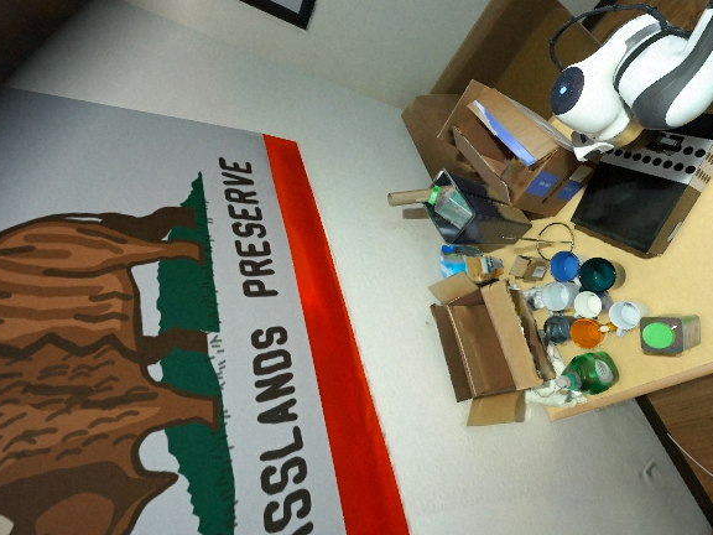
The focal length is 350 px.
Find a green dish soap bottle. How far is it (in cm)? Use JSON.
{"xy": [597, 377], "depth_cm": 95.1}
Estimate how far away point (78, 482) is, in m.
0.530
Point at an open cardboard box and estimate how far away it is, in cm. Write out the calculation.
Pixel: (508, 339)
Edges: (459, 271), (516, 410)
Span in the image = √((516 - 459)² + (410 - 271)²) = 150 px
Physical span ≈ 40.5 cm
Depth = focal length · physical span / span in the image = 350 · 40.5 / 150 = 94.5 cm
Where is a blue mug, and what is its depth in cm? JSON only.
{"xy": [561, 268], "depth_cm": 116.7}
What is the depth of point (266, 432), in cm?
70.3
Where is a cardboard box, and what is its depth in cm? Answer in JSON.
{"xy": [553, 176], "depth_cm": 101.5}
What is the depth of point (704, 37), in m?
0.410
